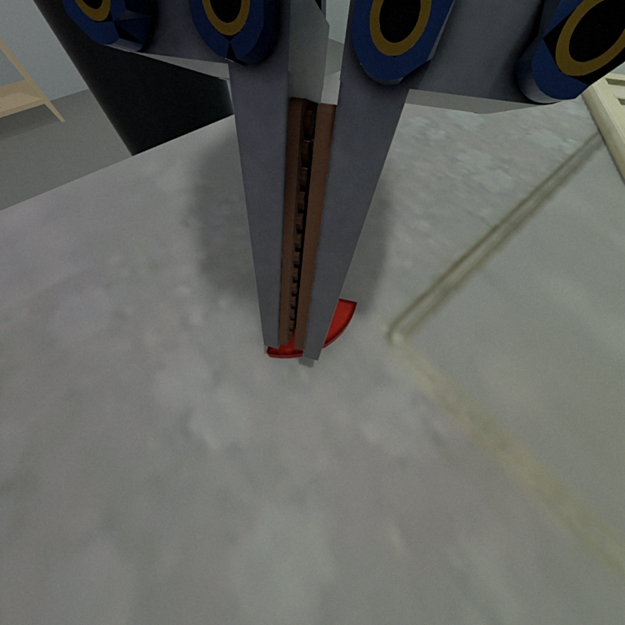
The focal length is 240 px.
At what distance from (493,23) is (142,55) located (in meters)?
0.35

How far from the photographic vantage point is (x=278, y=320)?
2.44 inches

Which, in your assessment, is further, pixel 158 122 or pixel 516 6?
pixel 158 122

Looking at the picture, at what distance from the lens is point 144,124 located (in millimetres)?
277

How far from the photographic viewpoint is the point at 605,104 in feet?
0.48

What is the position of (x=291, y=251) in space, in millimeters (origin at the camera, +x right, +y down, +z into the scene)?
(-4, -13, 50)

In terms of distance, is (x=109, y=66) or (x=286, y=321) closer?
(x=286, y=321)

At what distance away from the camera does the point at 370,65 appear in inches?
1.08

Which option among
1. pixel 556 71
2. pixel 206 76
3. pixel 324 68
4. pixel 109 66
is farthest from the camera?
pixel 206 76

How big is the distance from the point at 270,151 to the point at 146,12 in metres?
0.02

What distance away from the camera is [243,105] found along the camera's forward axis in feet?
0.12

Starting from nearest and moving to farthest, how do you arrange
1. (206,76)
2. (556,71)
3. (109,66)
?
(556,71)
(109,66)
(206,76)

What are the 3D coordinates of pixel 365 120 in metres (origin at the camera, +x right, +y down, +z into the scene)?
(0.008, -0.027, 0.034)

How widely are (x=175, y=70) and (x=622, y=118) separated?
36.5 centimetres

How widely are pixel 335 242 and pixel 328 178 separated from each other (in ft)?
0.04

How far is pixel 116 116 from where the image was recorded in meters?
0.28

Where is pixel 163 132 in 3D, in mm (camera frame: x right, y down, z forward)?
(-177, -213, 286)

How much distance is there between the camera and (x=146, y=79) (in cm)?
24.5

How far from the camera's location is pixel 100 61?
0.762 ft

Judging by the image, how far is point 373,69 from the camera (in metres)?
0.03

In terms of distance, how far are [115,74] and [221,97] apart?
0.357 feet

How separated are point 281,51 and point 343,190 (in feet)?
0.06

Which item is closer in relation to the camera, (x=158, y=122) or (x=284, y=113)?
(x=284, y=113)
